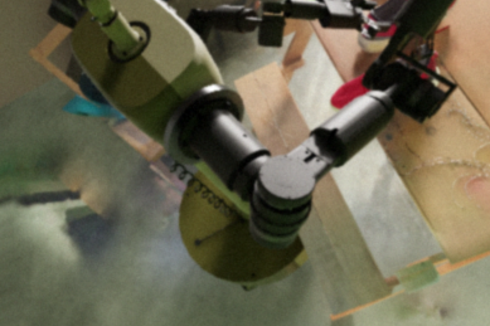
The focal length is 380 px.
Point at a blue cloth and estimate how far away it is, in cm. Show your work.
Position in the image: (87, 106)
Opposite edges: (68, 102), (120, 119)
Size in pixels = √((120 - 68)² + (119 - 102)²) = 55 px
True size ≈ 21.3 cm
Distance from the camera = focal length × true size / size in pixels = 380 × 21.3 / 55 = 147.2 cm
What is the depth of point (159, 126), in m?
0.672
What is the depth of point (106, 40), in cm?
71.5
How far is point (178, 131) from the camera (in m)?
0.652
